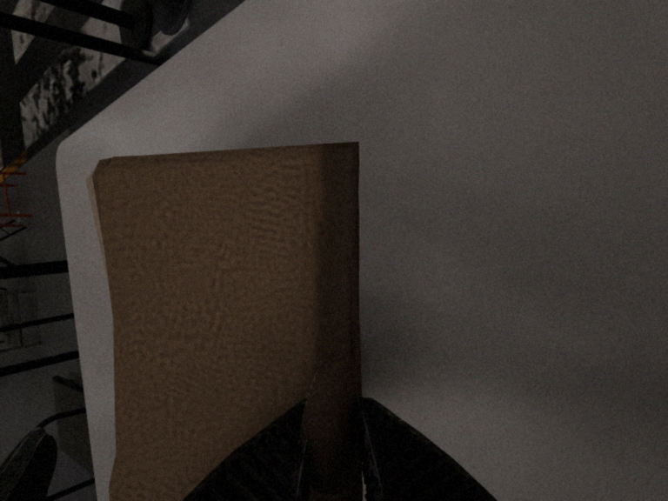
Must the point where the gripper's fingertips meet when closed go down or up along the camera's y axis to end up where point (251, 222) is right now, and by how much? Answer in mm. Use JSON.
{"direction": "up", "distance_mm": 54}

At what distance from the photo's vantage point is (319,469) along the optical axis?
10.0cm

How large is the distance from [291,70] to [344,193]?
213mm

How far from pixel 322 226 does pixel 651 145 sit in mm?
145

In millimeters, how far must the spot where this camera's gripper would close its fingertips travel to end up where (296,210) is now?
58

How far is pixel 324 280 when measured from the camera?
119mm

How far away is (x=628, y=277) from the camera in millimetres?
178

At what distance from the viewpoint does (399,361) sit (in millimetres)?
258

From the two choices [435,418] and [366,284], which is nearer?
[435,418]

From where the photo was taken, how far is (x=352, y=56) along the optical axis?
0.261 metres

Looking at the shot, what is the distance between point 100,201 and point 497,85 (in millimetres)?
183

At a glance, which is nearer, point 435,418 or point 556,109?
point 556,109

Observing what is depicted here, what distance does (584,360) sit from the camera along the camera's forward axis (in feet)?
0.628

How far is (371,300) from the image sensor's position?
26.8 centimetres

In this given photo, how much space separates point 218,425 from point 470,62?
20.2 centimetres

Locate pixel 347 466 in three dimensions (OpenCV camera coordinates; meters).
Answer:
(0.003, 0.056, 0.108)

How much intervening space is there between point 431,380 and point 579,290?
0.315ft

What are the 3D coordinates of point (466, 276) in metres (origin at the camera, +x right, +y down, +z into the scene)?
(0.071, 0.014, 0.225)

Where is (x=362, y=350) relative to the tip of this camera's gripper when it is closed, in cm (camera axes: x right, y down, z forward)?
(1.8, 2.1, 15.7)

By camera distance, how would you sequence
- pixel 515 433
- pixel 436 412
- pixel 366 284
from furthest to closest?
pixel 366 284
pixel 436 412
pixel 515 433

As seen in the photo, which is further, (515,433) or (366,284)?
(366,284)

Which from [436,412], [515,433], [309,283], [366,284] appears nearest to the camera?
[309,283]

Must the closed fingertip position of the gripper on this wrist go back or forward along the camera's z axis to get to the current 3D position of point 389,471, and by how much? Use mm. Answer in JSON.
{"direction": "back", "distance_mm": 27}

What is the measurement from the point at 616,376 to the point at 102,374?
0.615 m

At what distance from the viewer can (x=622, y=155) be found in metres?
0.175

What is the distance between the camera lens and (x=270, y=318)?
0.404 feet

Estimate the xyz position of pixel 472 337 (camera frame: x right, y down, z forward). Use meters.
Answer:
(0.075, 0.047, 0.225)
